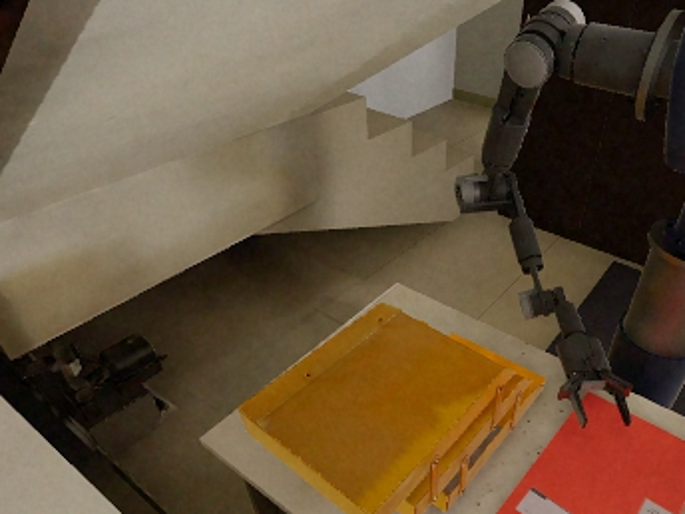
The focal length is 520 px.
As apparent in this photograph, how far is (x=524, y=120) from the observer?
1.020 metres

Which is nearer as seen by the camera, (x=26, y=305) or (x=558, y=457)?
(x=558, y=457)

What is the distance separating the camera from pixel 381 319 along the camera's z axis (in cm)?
91.7

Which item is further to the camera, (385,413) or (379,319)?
(379,319)

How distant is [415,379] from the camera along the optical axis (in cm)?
81.3

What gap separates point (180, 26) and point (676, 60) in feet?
2.326

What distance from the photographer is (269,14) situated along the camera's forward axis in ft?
2.143

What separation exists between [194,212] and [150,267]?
0.211 metres

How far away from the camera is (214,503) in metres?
1.659

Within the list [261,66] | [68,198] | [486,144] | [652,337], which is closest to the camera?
[261,66]

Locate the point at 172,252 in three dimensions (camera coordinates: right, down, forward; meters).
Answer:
(-0.497, -0.003, 1.714)

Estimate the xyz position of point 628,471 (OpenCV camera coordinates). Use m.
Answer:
(0.507, 0.382, 0.811)

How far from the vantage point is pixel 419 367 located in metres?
0.833

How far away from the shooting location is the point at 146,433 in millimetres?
1898

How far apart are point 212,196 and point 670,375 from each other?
1.400 metres

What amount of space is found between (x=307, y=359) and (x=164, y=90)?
1.411ft

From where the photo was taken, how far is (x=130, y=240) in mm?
1604
